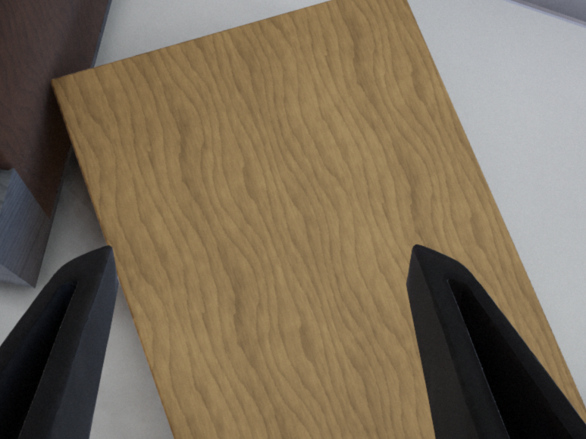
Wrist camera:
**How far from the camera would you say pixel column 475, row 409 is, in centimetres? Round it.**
about 9 cm

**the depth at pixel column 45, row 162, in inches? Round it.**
about 11 in

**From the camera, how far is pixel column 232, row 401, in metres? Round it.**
about 0.25 m

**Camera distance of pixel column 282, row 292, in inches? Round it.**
about 10 in

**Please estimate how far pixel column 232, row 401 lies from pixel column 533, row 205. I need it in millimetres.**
about 209 mm

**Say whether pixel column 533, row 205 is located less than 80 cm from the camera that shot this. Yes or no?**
yes

